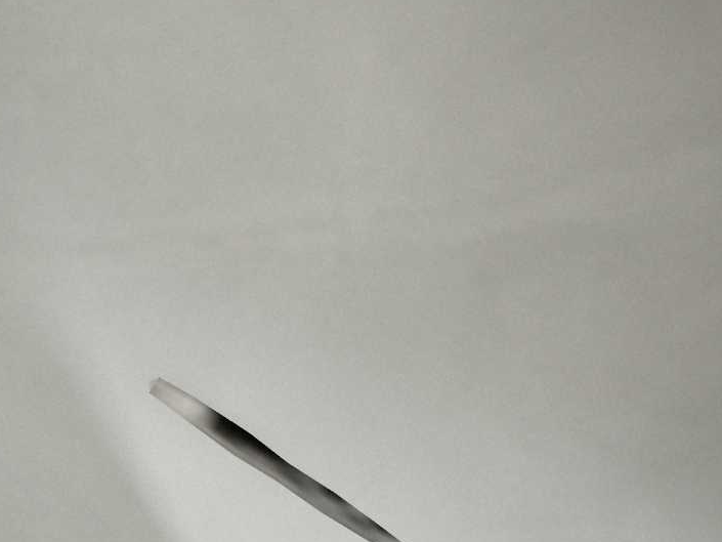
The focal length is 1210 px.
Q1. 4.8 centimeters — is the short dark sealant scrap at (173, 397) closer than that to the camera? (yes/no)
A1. no

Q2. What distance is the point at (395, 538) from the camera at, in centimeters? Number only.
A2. 9.8

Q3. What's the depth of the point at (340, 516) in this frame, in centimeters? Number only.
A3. 9.9

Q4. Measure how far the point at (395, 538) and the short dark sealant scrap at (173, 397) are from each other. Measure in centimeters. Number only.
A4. 2.2

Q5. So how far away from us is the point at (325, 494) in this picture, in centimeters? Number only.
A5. 9.9

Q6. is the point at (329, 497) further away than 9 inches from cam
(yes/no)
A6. no

